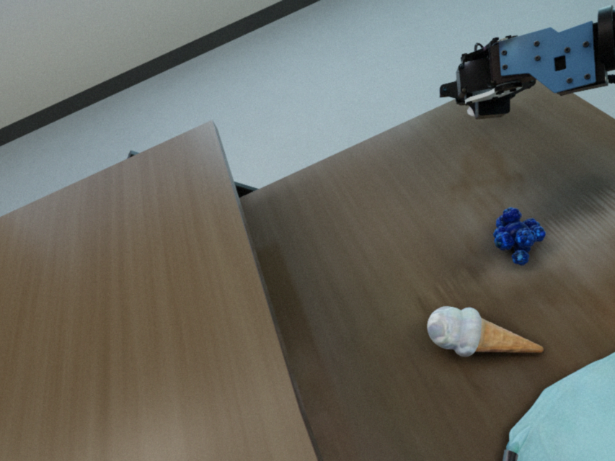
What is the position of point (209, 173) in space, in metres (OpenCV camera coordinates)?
(-0.104, -0.060, 0.478)

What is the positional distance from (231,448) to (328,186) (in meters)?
0.381

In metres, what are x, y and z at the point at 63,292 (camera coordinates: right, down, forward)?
(-0.231, 0.058, 0.425)

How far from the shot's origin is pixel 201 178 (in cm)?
47.7

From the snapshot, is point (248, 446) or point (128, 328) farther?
point (128, 328)

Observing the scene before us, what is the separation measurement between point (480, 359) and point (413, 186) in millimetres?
232

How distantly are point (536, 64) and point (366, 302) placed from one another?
0.875 feet

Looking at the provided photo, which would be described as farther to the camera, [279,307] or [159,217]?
[279,307]

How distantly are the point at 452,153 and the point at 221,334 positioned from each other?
1.261ft

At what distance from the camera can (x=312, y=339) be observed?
0.463 m

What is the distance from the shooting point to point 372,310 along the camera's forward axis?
0.464 m

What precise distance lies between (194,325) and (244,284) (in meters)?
0.051

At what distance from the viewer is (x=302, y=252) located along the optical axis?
541 mm

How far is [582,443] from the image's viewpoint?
338mm

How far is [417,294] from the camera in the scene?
46.1 cm

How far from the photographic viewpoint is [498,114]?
0.460 metres

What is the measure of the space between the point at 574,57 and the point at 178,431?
0.401 metres

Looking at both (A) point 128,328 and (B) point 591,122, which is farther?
(B) point 591,122

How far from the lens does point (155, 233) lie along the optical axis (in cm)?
44.1

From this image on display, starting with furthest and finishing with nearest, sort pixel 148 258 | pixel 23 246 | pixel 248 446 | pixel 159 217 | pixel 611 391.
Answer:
pixel 23 246 → pixel 159 217 → pixel 148 258 → pixel 611 391 → pixel 248 446

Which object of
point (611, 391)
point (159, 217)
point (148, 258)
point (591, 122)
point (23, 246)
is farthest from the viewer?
point (591, 122)

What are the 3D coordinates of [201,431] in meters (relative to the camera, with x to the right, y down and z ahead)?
(-0.070, 0.133, 0.298)

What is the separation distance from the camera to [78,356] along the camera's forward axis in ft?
1.212
